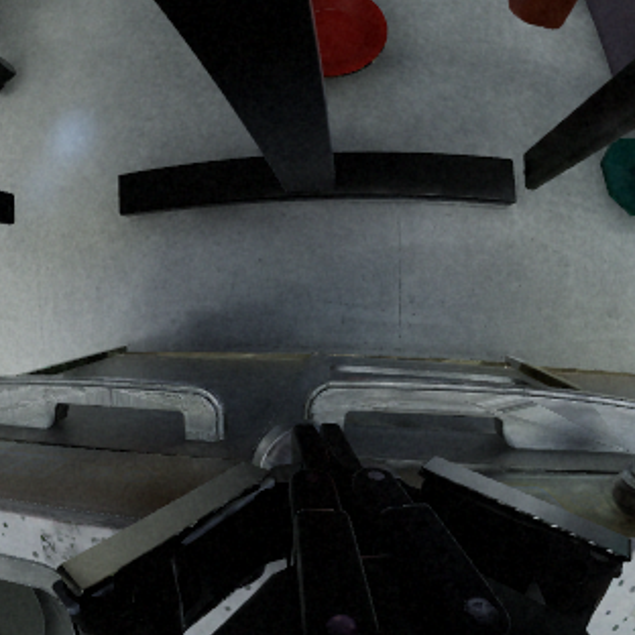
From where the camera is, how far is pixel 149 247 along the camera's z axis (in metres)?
0.723

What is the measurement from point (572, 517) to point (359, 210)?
0.637 metres

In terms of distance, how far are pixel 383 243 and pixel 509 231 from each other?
19.9 cm

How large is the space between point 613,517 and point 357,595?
178 millimetres

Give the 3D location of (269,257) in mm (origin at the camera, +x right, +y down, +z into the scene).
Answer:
(-70, -91, 713)

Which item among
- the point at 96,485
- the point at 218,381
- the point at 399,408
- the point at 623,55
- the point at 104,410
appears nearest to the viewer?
the point at 96,485

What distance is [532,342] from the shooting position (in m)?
0.696

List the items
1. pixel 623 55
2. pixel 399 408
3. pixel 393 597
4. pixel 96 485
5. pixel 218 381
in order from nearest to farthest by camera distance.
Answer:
1. pixel 393 597
2. pixel 96 485
3. pixel 399 408
4. pixel 218 381
5. pixel 623 55

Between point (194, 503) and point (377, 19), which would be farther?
point (377, 19)

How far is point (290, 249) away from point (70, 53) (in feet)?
1.842

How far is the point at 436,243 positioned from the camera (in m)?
0.698

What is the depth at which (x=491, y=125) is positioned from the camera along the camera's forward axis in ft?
2.238

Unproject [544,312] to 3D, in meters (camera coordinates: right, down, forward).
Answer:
(0.355, -0.021, 0.692)

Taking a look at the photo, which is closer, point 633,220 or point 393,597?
point 393,597

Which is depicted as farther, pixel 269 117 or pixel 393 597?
pixel 269 117

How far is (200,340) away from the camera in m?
0.726

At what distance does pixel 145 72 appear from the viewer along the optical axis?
2.319 feet

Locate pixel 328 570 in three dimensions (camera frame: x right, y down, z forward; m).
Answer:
(0.003, 0.045, 0.077)

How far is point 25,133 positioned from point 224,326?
21.03 inches

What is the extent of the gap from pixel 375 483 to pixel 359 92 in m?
0.698

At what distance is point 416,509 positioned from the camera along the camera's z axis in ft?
0.326

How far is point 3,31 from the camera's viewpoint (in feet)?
2.346

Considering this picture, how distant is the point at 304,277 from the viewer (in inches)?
28.02
